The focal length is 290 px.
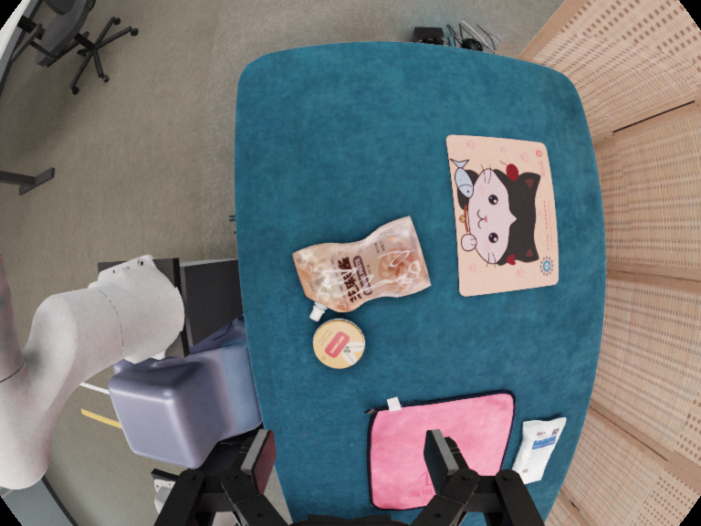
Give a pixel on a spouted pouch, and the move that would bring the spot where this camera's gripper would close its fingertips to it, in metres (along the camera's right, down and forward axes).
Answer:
[317, 269], offset (-0.046, -0.092, 0.260)

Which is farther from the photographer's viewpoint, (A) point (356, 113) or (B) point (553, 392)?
(B) point (553, 392)

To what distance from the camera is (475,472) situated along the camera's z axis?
0.096 m

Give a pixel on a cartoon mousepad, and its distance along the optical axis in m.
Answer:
(504,230), 0.422 m

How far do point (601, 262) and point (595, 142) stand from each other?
0.464 m

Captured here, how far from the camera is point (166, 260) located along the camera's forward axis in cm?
41.2

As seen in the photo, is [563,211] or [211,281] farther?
[211,281]

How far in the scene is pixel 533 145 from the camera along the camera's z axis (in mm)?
412

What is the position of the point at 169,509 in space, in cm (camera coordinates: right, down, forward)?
(-6.9, 9.3, 6.6)

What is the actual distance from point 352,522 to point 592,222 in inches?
24.03

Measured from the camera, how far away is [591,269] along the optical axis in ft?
1.404

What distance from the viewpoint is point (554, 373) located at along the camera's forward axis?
440 millimetres

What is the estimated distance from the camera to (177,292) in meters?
0.416

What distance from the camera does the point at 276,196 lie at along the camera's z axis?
1.390 ft

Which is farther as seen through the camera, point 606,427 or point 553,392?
point 606,427

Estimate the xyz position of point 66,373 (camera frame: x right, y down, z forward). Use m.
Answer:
(-0.293, 0.114, 0.179)

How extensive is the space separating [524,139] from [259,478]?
0.566 metres

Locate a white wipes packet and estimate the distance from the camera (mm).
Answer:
(538, 444), 417 mm

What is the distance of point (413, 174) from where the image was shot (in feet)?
1.381

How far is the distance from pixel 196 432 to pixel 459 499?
0.579m
